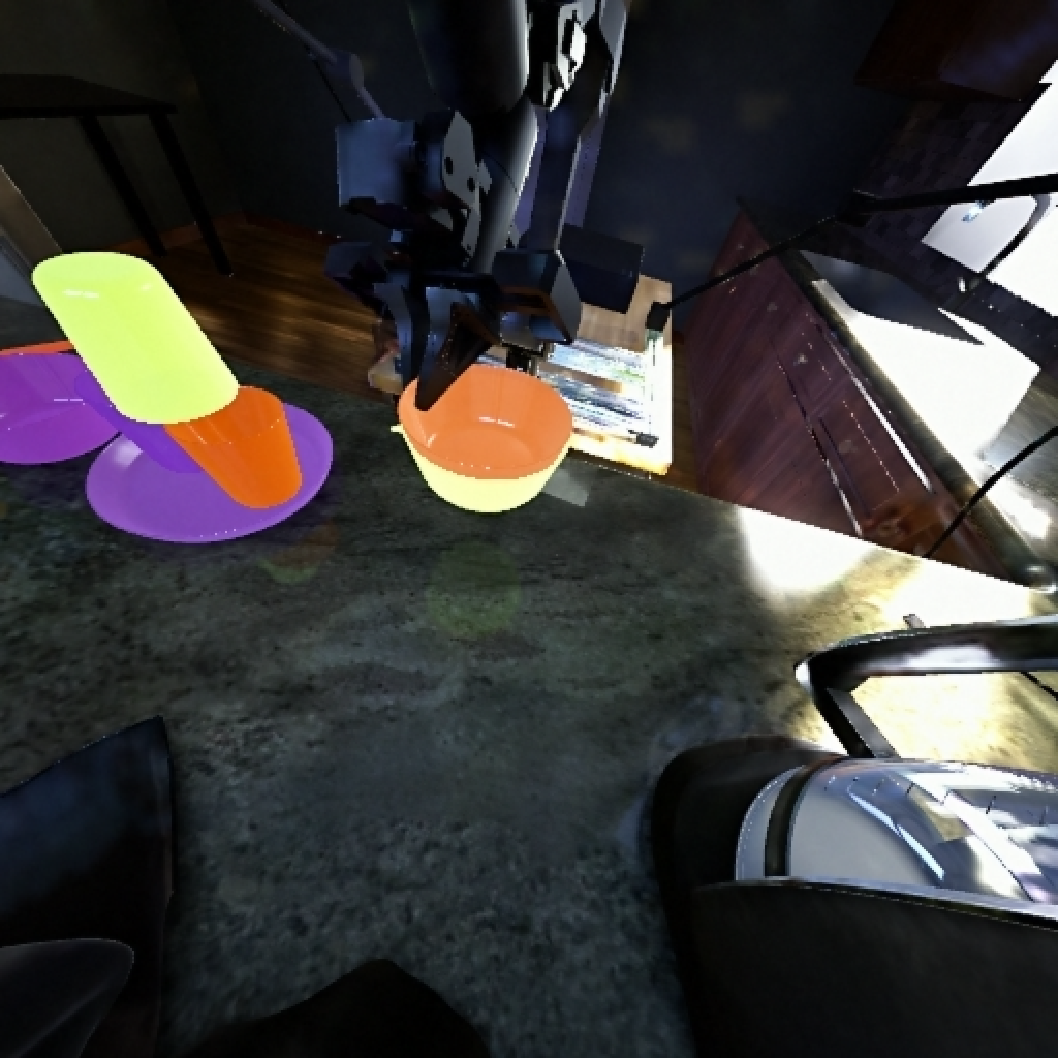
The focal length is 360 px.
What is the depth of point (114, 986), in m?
0.148
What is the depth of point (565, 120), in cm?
40.4
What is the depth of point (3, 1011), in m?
0.119
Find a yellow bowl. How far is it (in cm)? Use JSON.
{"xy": [453, 482], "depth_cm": 22.5}
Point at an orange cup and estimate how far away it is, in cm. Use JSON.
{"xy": [265, 480], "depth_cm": 29.9}
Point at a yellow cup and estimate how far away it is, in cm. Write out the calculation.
Pixel: (176, 358)
Endpoints: (87, 367), (180, 301)
Size in pixels = √((180 - 87)² + (367 - 301)²) = 114 px
Actual size ≈ 7.1 cm
Distance = focal length × actual size / size in pixels = 360 × 7.1 / 114 = 22.4 cm
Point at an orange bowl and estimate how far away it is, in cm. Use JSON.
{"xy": [511, 432], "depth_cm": 30.6}
